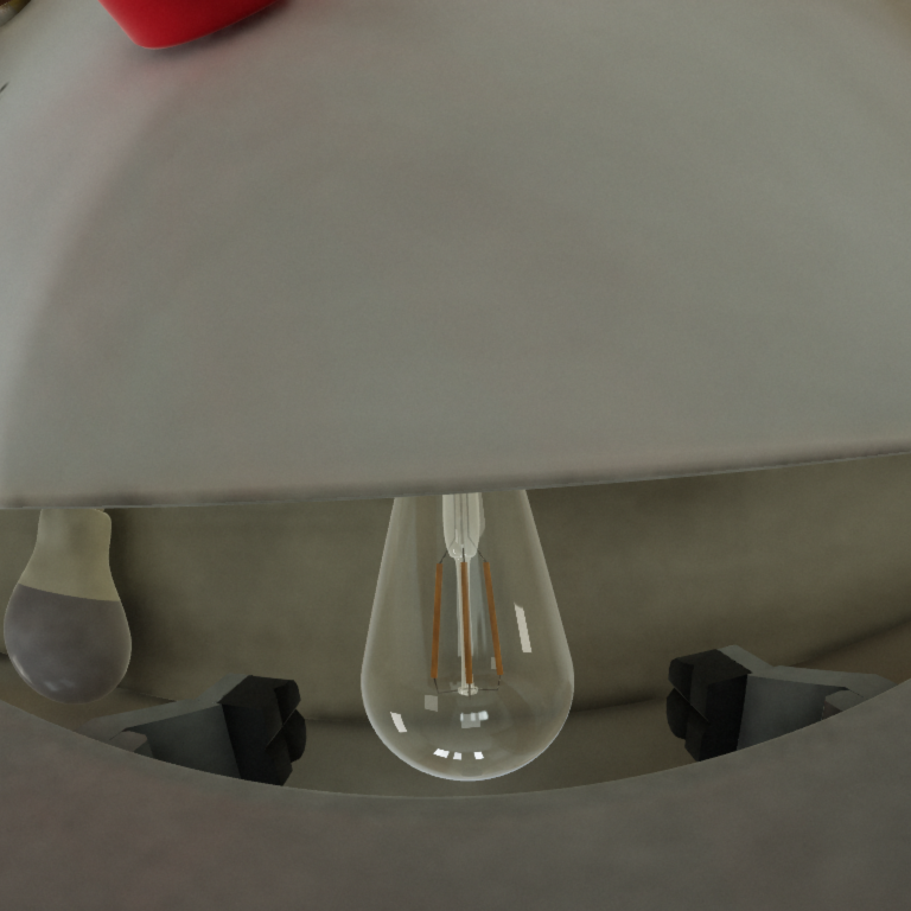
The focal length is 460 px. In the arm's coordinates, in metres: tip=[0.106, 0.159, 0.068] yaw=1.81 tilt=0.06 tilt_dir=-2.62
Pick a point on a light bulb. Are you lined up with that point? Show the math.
Light bulb: pixel (49, 624)
Going straight down, the gripper lands at: (485, 679)
Offset right in the picture ~ -0.155 m
Offset up in the picture ~ 0.002 m
Picture right, in the arm's axes = (cos(yaw), sin(yaw)) = (cos(1.81), sin(1.81)) = (-0.237, 0.972)
Picture up, in the arm's axes = (-sin(yaw), cos(yaw)) = (-0.972, -0.237)
Move = offset right * picture right + offset up * picture up = -0.155 * (-0.237, 0.972) + 0.002 * (-0.972, -0.237) = (0.035, -0.151) m
Goal = tip + move = (0.106, 0.159) + (0.035, -0.151) = (0.141, 0.008) m
Length of the move = sqrt(0.035**2 + (-0.151)**2) = 0.155 m
Lined up (within 0.02 m)? 0.155 >= 0.02, so no
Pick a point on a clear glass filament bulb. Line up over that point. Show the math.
Clear glass filament bulb: pixel (445, 568)
Going straight down, the gripper lands at: (485, 679)
Offset right in the picture ~ -0.008 m
Offset up in the picture ~ 0.027 m
Picture right, in the arm's axes = (cos(yaw), sin(yaw)) = (cos(1.81), sin(1.81)) = (-0.237, 0.972)
Picture up, in the arm's axes = (-sin(yaw), cos(yaw)) = (-0.972, -0.237)
Move = offset right * picture right + offset up * picture up = -0.008 * (-0.237, 0.972) + 0.027 * (-0.972, -0.237) = (-0.024, -0.014) m
Goal = tip + move = (0.106, 0.159) + (-0.024, -0.014) = (0.082, 0.145) m
Length of the move = sqrt((-0.024)**2 + (-0.014)**2) = 0.028 m
Lined up before the move (within 0.02 m)? 0.028 >= 0.02, so no
